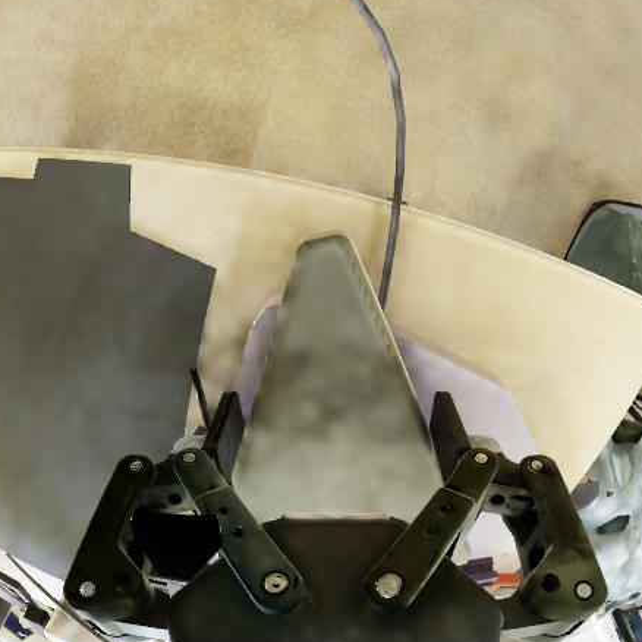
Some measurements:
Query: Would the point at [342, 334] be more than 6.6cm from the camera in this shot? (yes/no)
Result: yes
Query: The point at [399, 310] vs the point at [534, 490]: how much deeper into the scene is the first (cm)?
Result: The gap is 7.2cm.
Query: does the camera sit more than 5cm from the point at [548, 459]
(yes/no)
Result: yes
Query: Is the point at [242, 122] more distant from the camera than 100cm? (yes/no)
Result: no
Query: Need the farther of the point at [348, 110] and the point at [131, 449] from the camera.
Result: It would be the point at [348, 110].
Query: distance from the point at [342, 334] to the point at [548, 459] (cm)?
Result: Roughly 8.4cm in a straight line.
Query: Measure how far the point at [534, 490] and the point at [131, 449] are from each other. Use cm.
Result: It comes to 21.9cm.
